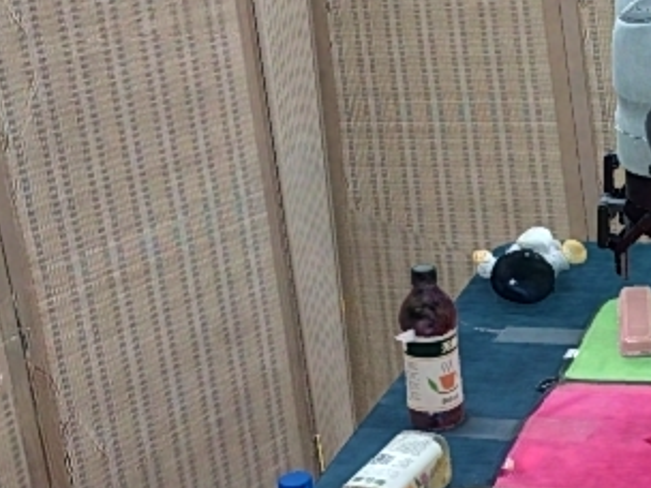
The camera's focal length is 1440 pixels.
Work out which of the pink cloth at pixel <585, 446> and pixel <80, 208> is closer to the camera. The pink cloth at pixel <585, 446>.
How far does the camera sit from the dark brown bottle at pixel <433, 377>? 1.63 m.
Depth reading at pixel <311, 236>? 2.53 m.
What's the distance from my viewpoint to pixel <101, 469>? 2.05 m.
What's the z-distance of pixel <91, 360> from the camera? 2.01 m.
Say the depth of pixel <315, 452>. 2.37 m.
What's the depth to pixel <365, 118>? 2.73 m.
